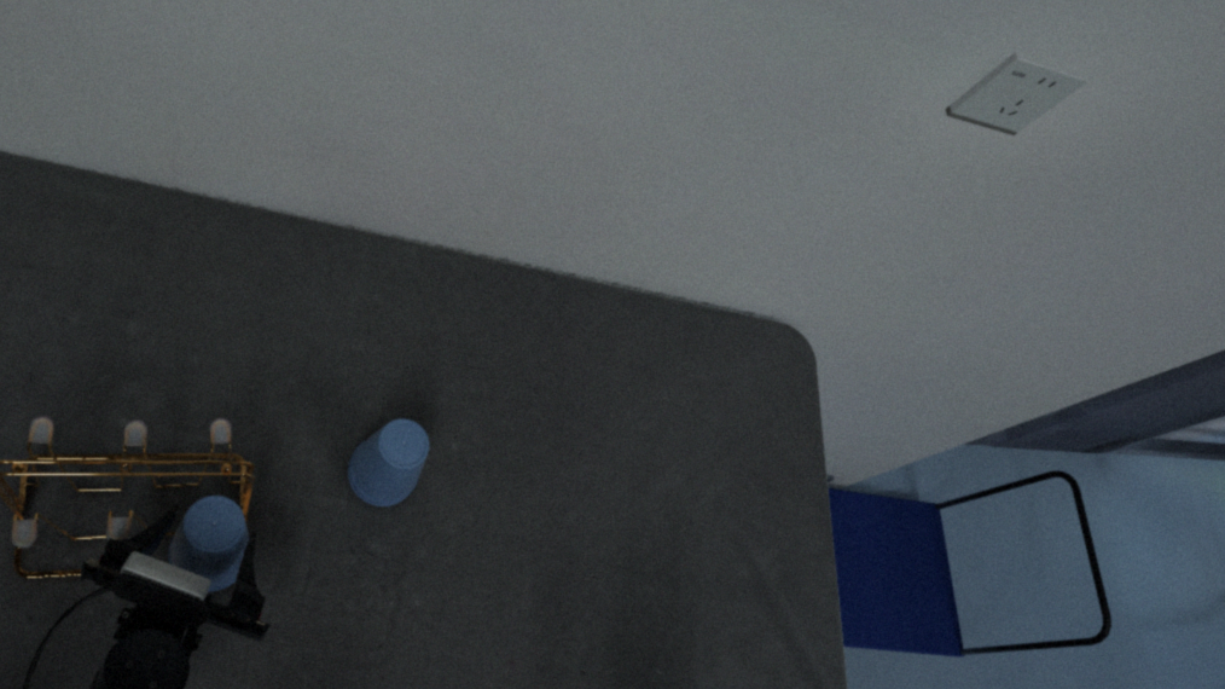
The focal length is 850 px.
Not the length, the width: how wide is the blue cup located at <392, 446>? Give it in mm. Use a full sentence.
Side to side, the width of the blue cup located at <392, 446> is about 80 mm.
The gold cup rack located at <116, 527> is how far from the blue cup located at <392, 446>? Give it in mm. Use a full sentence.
As the crow flies, the blue cup located at <392, 446> to the gold cup rack located at <116, 527> is 281 mm.
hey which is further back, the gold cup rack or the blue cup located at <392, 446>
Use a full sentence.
In terms of distance to the camera, between the gold cup rack and the blue cup located at <392, 446> the larger belongs to the blue cup.
